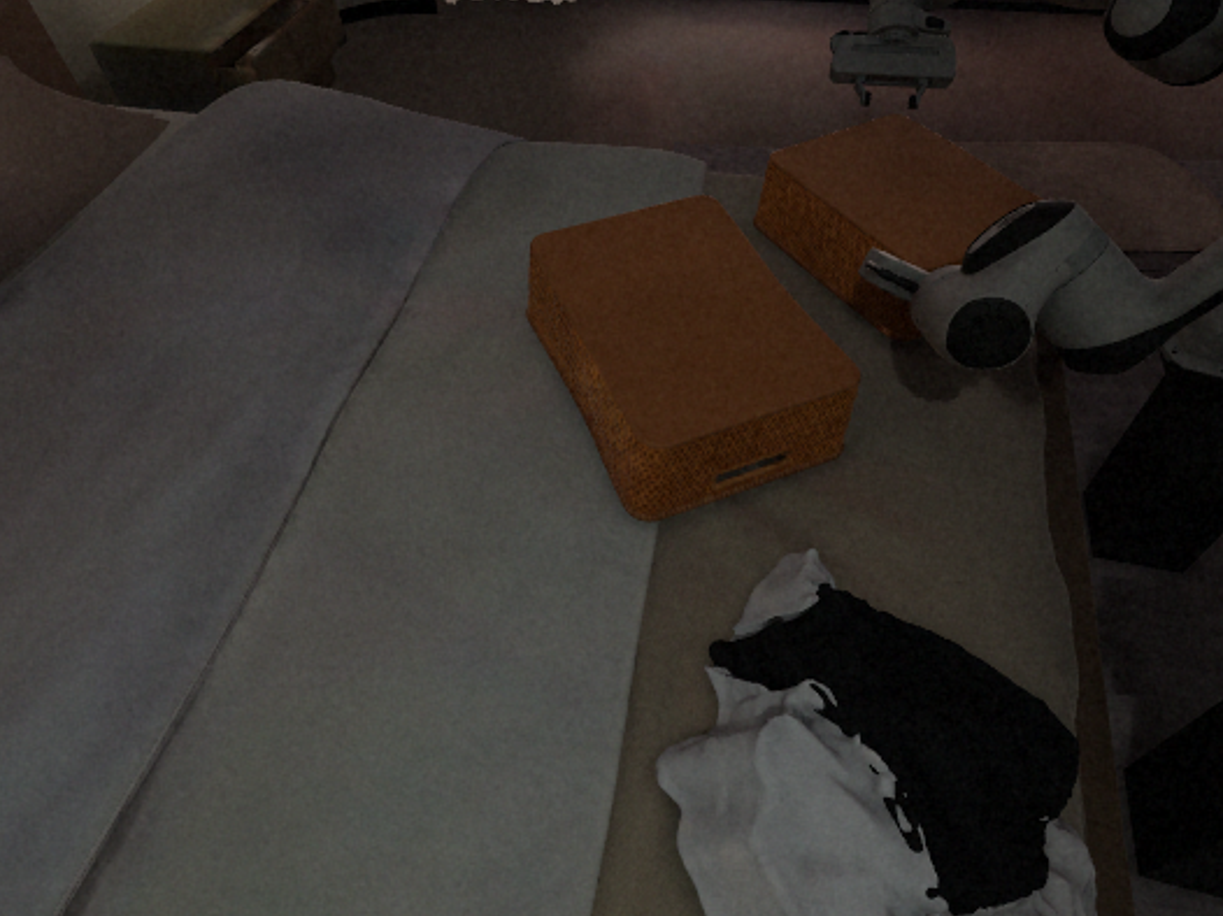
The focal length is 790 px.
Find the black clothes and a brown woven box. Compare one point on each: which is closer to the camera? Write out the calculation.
Black clothes: at (980, 726), depth ≈ 68.4 cm
Brown woven box: at (659, 310), depth ≈ 93.7 cm
Compare the depths: 68.4 < 93.7
Closer: black clothes
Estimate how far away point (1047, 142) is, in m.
2.208
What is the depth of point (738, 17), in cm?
288.6
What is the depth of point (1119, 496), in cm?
130.6
